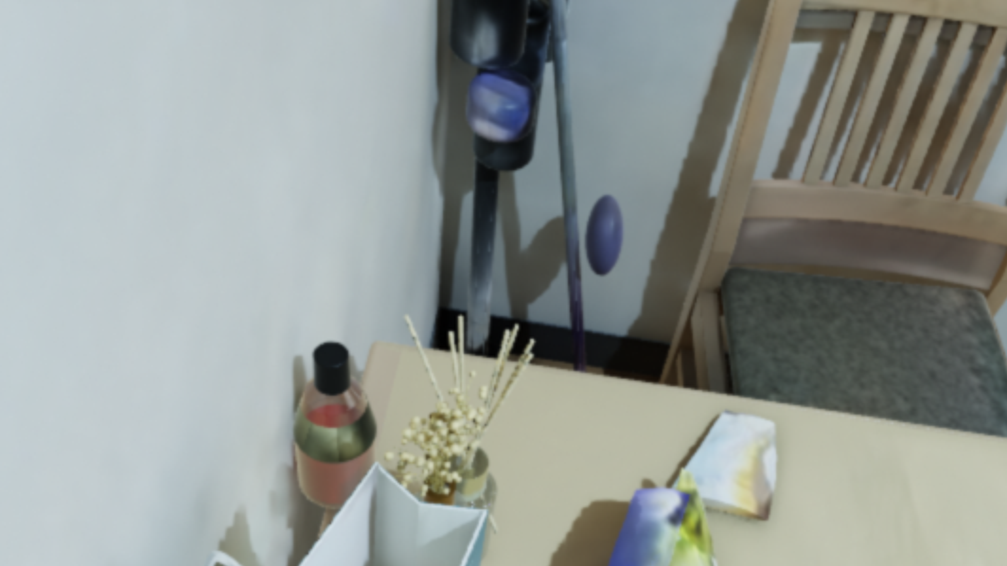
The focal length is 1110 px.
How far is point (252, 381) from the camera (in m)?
0.661
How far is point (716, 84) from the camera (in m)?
1.494
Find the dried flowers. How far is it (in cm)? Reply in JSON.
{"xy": [455, 424], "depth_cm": 62.8}
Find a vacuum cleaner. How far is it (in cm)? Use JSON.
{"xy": [515, 63], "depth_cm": 130.8}
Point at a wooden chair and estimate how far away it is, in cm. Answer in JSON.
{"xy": [953, 370], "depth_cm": 155.8}
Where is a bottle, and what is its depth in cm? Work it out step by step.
Location: (337, 449)
Edge pixels: (293, 424), (376, 424)
Span in the image = 376 − 293 = 83 px
True span ≈ 5.6 cm
Distance from the camera = focal length × true span ÷ span in the image = 1110 × 5.6 ÷ 83 = 74.9 cm
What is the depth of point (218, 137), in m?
0.524
